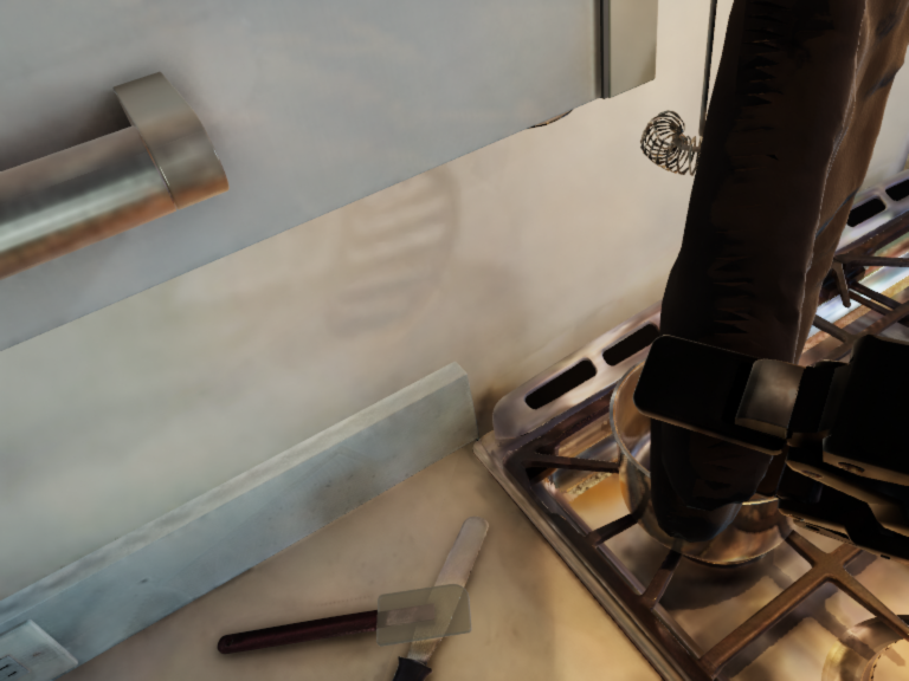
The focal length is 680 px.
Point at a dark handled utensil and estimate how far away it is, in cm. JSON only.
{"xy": [429, 609], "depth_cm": 60.9}
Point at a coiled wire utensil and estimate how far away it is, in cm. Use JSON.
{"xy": [679, 140], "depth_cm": 30.0}
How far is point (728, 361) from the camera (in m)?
0.173
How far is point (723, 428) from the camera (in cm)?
16.8
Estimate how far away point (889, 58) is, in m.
0.245
